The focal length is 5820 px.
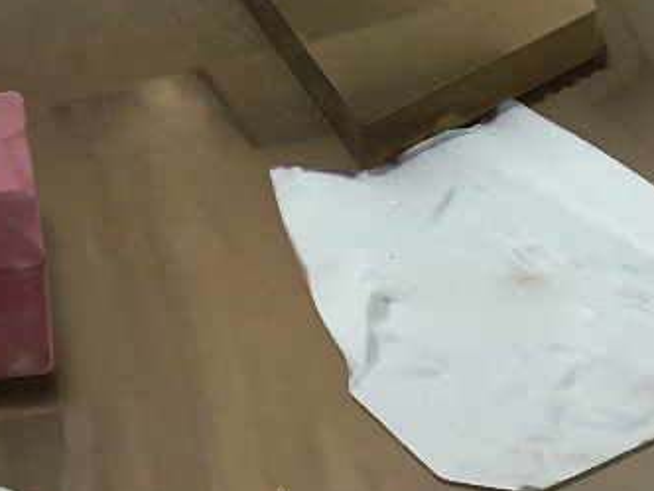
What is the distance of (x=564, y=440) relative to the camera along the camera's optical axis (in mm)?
1947

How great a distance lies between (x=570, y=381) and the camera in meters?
1.978

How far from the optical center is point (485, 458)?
76.37 inches

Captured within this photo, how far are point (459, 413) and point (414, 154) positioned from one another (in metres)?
0.171

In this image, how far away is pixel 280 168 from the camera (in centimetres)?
210.7

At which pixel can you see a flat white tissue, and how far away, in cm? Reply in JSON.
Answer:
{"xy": [519, 324], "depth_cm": 201.0}

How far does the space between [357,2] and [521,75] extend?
7.1 centimetres

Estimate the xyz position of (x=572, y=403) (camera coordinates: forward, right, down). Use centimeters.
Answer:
(196.6, 8.3, 5.3)

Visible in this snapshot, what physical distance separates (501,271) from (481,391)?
0.076 meters

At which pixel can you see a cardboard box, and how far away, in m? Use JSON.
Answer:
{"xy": [371, 18], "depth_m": 2.159}

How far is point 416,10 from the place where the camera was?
85.14 inches

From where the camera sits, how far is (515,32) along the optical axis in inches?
84.49

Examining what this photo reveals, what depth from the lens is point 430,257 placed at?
204.8 centimetres

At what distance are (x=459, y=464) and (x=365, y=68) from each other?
0.236 m

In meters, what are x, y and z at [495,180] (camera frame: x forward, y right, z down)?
(2.091, 0.061, -0.023)

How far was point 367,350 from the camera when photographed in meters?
2.000
